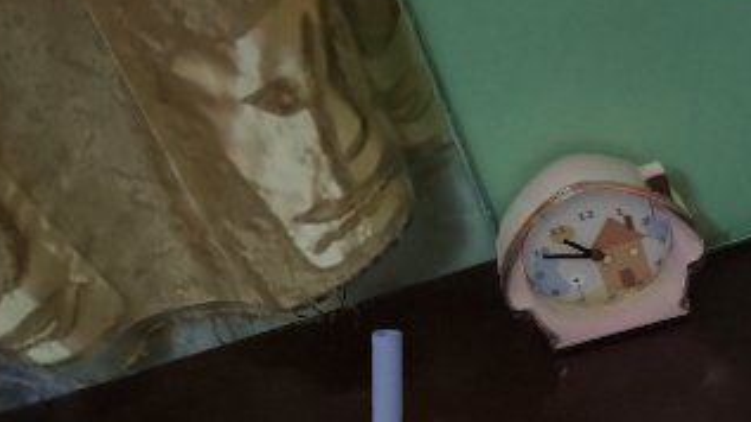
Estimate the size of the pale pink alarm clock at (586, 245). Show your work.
Real size ≈ 10.8 cm
Endpoints: (500, 269), (691, 216)
Size in the image = √((691 − 500)² + (269 − 216)²) = 198 px
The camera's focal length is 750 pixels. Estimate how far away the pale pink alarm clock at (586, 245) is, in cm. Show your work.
Depth = focal length × real size / size in the image = 750 × 10.8 / 198 = 40.9 cm
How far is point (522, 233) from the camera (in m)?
0.418
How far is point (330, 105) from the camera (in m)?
0.423
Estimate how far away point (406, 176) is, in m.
0.490
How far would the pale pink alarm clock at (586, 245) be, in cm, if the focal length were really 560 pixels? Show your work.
Depth = focal length × real size / size in the image = 560 × 10.8 / 198 = 30.5 cm
